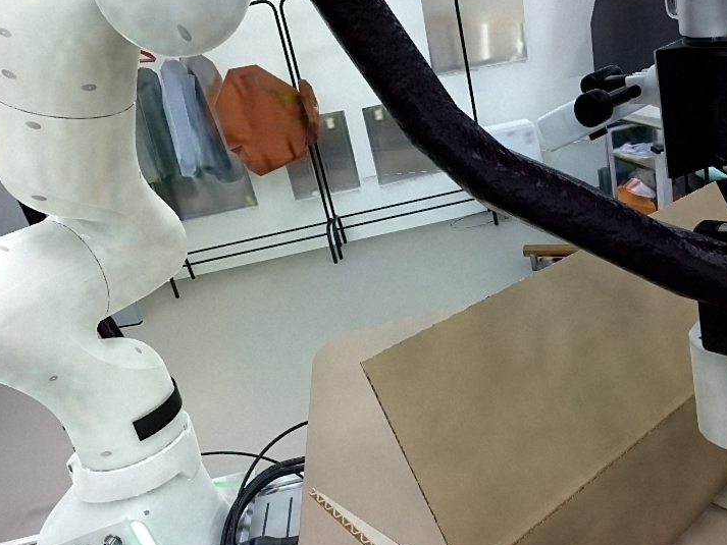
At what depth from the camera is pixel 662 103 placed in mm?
286

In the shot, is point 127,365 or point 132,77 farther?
point 127,365

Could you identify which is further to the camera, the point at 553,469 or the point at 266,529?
the point at 266,529

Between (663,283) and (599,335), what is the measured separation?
0.728 feet

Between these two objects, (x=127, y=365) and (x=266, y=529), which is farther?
(x=266, y=529)

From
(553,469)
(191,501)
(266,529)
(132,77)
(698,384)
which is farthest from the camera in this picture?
(266,529)

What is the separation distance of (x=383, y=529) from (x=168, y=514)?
0.274 meters

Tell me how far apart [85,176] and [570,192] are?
0.459 metres

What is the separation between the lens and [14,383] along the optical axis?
60.3 centimetres

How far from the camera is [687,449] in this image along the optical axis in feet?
1.412

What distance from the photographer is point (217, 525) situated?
74.2 centimetres

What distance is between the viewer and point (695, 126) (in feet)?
0.910

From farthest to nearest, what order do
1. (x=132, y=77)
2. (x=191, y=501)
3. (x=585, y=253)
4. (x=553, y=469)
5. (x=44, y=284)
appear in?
(x=191, y=501) → (x=44, y=284) → (x=132, y=77) → (x=585, y=253) → (x=553, y=469)

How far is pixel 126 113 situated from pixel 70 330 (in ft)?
0.665

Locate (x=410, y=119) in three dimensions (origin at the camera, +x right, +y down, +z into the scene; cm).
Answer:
(1.5, -4.9, 20.7)

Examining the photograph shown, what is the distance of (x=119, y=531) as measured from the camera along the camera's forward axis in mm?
685

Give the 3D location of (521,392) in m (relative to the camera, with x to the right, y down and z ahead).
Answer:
(0.092, 0.070, 0.370)

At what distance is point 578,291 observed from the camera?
406 mm

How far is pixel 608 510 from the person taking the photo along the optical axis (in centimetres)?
38.9

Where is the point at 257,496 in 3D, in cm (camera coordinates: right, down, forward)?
(-13.5, 28.8, 84.9)

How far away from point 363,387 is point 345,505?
0.662 feet

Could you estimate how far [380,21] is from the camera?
0.201 metres

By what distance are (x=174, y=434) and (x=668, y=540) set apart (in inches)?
19.18
